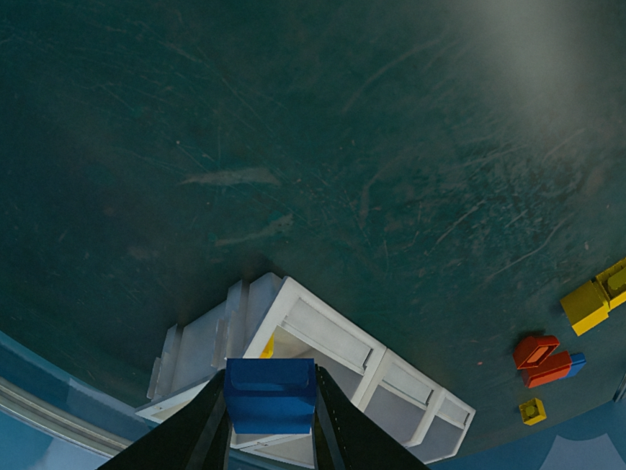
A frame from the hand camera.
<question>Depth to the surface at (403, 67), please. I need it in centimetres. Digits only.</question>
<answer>18</answer>
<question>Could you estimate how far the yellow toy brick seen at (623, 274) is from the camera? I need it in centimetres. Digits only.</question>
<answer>28</answer>
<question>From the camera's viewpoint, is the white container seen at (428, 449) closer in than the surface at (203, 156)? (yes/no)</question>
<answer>no</answer>
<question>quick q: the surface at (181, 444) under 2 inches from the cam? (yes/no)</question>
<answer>no</answer>
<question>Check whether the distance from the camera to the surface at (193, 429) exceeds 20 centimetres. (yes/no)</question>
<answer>no</answer>
